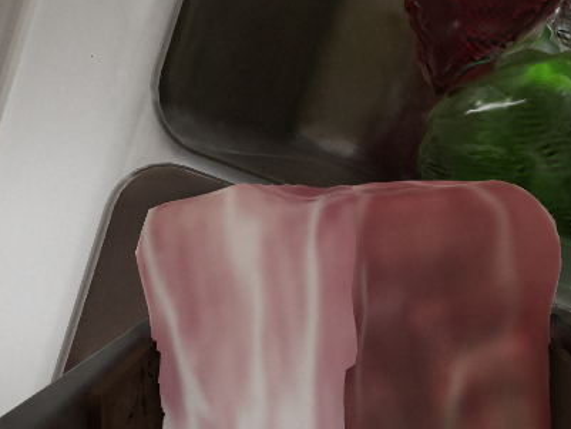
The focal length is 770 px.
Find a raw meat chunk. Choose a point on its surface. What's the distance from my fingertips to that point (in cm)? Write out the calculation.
Where the fingertips would meet: at (355, 382), depth: about 15.1 cm
Raw meat chunk: at (449, 371), depth: about 12.9 cm
Forward = object depth - fingertip depth = 12.9 - 15.1 = -2.2 cm
Right of the fingertips: about 1.6 cm
Down from the fingertips: about -0.6 cm
Distance = sqrt(forward^2 + right^2 + down^2) = sqrt((-2.2)^2 + 1.6^2 + (-0.6)^2) = 2.8 cm
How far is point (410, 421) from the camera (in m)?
0.13
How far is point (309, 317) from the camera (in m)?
0.13
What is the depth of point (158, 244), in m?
0.13
